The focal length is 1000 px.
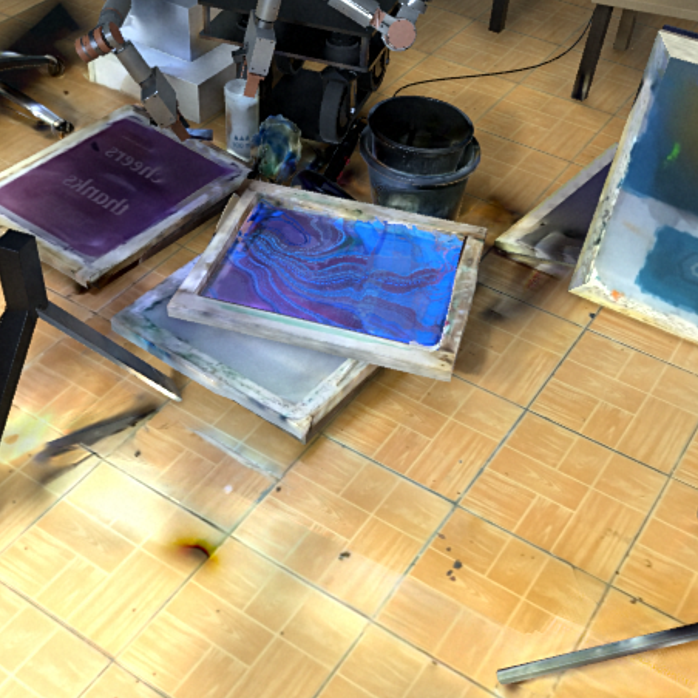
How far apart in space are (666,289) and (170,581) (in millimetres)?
1263

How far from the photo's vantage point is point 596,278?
2.33 m

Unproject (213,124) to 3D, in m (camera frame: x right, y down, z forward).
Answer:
(-0.385, -0.640, 2.852)

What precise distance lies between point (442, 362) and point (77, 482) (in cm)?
74.7

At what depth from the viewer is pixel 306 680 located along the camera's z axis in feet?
5.33

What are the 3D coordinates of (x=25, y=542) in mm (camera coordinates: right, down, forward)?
(-586, 351, 1783)

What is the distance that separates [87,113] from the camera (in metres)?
2.86

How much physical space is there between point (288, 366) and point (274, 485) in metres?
0.25

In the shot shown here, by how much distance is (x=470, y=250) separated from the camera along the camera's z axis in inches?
89.14

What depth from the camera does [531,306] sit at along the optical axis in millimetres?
2344

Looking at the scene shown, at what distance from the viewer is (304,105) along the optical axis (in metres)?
2.90

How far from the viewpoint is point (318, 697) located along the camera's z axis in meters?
1.60

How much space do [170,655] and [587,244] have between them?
4.299ft

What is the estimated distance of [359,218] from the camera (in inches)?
92.88

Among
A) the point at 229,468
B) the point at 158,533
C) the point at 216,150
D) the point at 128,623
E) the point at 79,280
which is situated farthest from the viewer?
the point at 216,150

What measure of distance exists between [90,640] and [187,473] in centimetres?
38.7

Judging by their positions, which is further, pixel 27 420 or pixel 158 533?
pixel 27 420

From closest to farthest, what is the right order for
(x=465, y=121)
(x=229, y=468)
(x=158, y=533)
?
(x=158, y=533) < (x=229, y=468) < (x=465, y=121)

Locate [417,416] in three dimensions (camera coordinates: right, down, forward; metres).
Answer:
(0.141, 0.139, 2.071)

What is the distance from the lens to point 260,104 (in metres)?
2.81

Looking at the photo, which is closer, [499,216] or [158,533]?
[158,533]

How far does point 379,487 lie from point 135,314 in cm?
63.5
